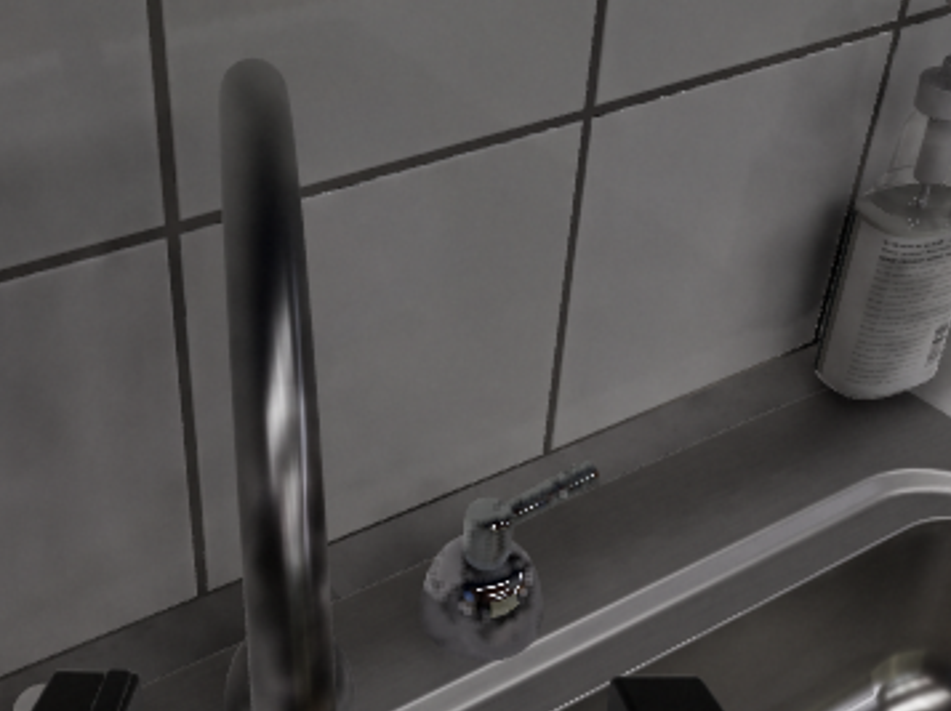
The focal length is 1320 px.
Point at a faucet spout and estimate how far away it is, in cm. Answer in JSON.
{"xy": [281, 613], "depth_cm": 24.6}
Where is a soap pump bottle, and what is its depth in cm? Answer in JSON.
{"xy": [901, 294], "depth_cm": 69.5}
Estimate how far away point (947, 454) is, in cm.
70.3
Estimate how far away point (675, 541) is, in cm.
64.7
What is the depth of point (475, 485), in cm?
68.6
